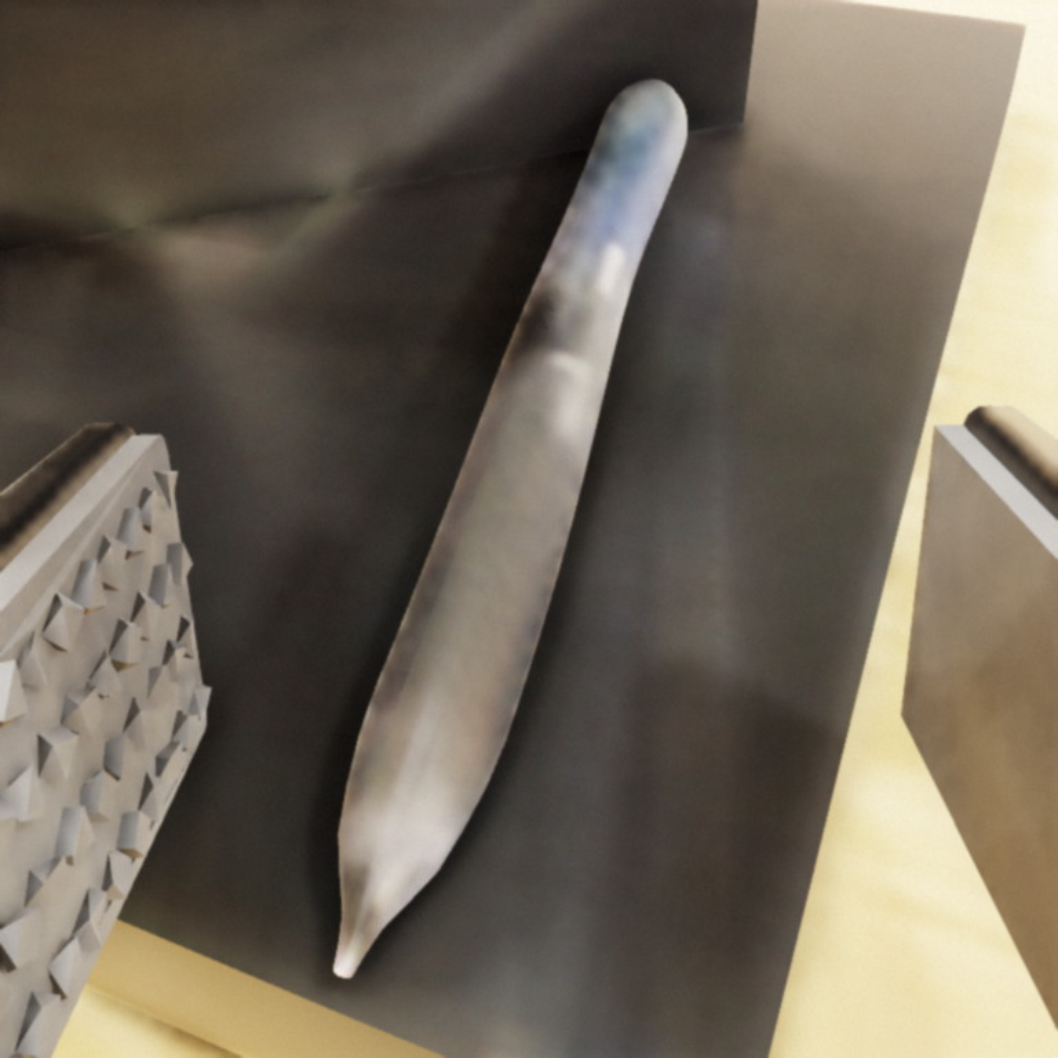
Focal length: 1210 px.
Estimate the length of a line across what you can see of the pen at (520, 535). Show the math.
Physical size ≈ 1.2 cm
Opposite edges: (446, 507), (563, 552)
Size in the image = √((563 - 446)² + (552 - 507)²) = 125 px
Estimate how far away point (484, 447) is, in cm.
11.7
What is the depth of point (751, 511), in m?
0.128
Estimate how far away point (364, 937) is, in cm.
8.7
